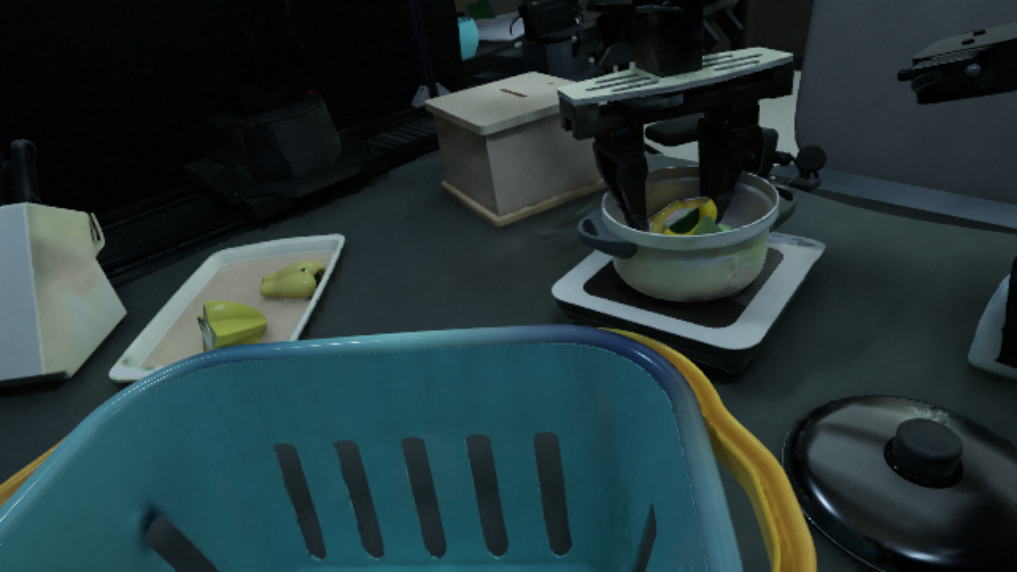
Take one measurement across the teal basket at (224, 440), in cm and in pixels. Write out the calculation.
Actual size: about 25.8 cm
Edge pixels: (50, 448), (767, 448)
Apparent size = 767 - 50 = 717 px
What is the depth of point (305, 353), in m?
0.26
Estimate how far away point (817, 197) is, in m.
0.58
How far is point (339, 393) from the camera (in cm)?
26.1
